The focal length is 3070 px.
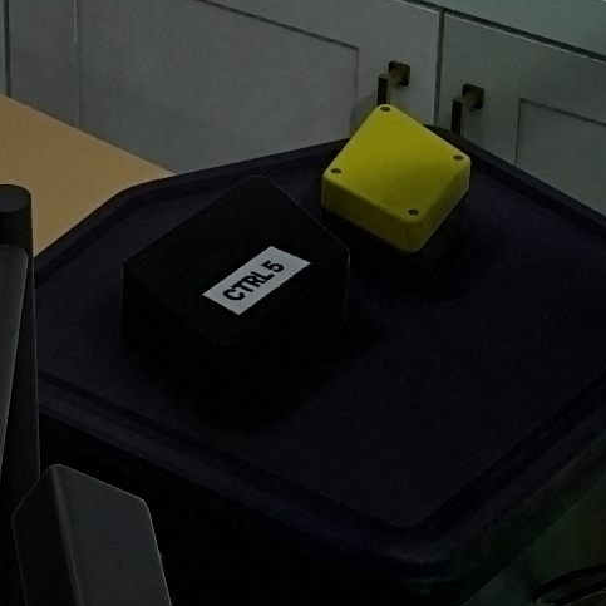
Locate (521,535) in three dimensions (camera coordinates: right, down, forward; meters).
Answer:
(0.120, 0.127, 1.686)

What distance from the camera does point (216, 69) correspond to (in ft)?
9.091

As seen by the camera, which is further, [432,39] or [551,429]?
[432,39]

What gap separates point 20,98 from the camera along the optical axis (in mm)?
2914

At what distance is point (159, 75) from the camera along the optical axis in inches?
110.66

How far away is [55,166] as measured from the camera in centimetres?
229.7

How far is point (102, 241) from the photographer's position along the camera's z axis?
1863 millimetres

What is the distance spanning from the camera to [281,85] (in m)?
2.739

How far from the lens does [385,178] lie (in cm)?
183.0

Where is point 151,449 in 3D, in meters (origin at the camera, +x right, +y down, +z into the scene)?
(-0.083, 0.080, 1.683)

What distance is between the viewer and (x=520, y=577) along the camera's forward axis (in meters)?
1.729

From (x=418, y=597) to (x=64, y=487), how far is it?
655 millimetres

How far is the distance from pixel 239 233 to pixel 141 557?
78.8 centimetres

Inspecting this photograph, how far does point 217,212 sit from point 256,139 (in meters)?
0.999

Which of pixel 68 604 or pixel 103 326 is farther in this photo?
pixel 103 326

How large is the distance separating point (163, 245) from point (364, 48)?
3.065ft
